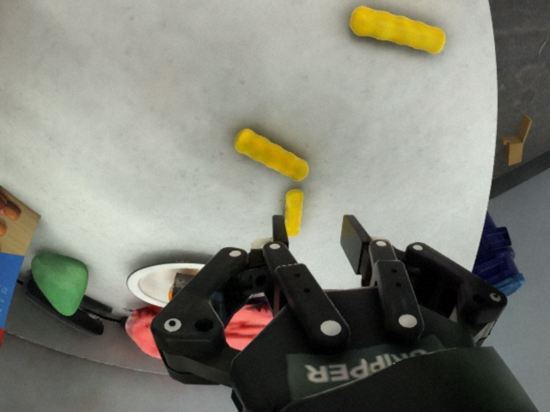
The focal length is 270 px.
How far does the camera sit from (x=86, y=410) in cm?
30.1

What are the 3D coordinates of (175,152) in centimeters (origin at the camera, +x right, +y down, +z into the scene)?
(-6.4, -3.5, 16.7)

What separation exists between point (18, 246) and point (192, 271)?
0.629ft

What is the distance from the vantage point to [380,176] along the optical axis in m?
0.201

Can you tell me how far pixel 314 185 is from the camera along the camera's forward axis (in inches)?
8.03

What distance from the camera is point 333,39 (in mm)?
118

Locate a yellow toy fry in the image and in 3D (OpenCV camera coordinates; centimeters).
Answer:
(295, 207), at (1.5, 0.1, 20.4)

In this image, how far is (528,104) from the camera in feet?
3.466

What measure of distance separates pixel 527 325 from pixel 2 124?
82.12 inches

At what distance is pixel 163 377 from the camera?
48.1cm

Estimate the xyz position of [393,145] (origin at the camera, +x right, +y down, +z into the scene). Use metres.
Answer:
(0.083, -0.042, 0.177)

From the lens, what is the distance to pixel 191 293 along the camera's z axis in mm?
91

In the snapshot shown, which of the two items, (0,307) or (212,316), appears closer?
(212,316)

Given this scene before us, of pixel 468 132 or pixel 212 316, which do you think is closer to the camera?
pixel 212 316

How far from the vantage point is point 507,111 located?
3.642ft

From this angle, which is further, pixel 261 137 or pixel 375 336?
pixel 261 137

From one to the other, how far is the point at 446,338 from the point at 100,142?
8.16 inches

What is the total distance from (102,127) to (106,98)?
22 mm
